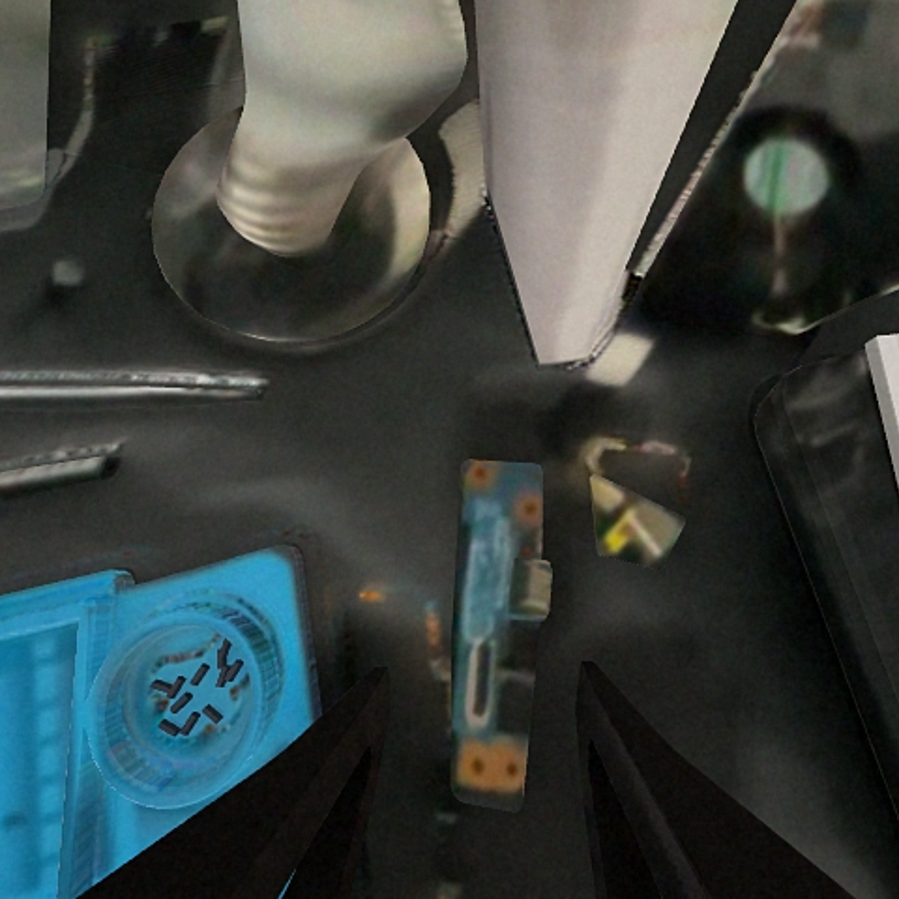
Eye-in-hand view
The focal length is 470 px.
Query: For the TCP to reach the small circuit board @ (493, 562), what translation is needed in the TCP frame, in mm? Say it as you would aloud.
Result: two millimetres to the right, then twenty millimetres up, then nineteen millimetres forward
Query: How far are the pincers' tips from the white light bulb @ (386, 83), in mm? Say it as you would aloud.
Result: one hundred thirty-four millimetres
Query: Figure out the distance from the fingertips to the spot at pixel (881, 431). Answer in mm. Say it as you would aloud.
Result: one hundred eight millimetres
